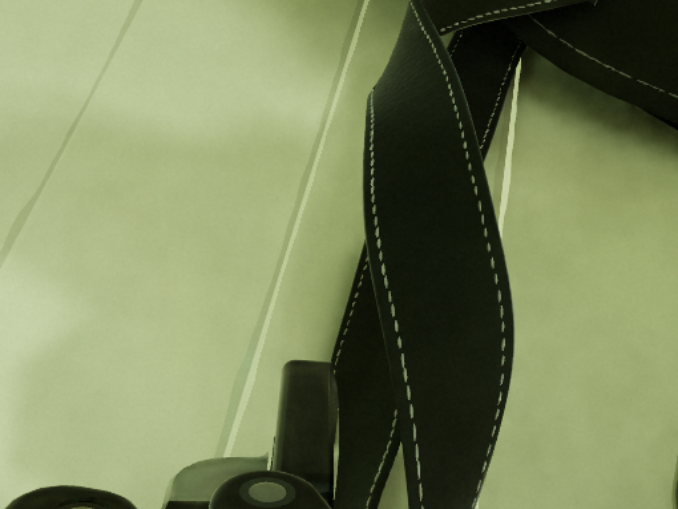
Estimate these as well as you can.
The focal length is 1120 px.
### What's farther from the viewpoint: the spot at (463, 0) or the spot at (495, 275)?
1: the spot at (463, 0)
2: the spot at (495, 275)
1: the spot at (463, 0)

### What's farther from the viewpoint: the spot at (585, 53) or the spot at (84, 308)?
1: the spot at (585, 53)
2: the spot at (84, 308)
1: the spot at (585, 53)

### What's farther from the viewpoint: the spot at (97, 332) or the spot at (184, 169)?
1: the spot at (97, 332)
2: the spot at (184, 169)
2: the spot at (184, 169)

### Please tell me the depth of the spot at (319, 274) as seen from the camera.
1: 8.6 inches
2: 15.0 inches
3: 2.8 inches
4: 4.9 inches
2: 15.0 inches

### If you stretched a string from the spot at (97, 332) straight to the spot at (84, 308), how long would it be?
0.4 inches.

